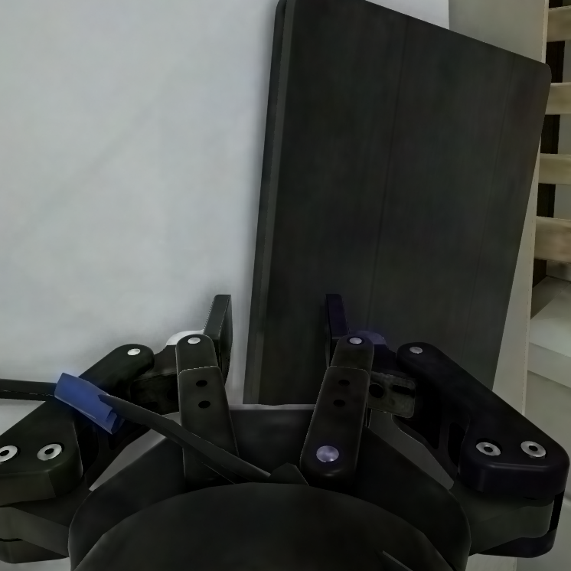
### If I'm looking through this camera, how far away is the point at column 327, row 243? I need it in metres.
I'd estimate 0.222 m.

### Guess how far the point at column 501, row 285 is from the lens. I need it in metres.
About 0.342 m from the camera.

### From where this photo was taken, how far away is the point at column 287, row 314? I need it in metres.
Maybe 0.219 m.

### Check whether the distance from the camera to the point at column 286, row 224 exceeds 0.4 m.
no

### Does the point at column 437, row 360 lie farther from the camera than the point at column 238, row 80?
no

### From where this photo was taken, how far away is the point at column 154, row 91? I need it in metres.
0.170 m or so.

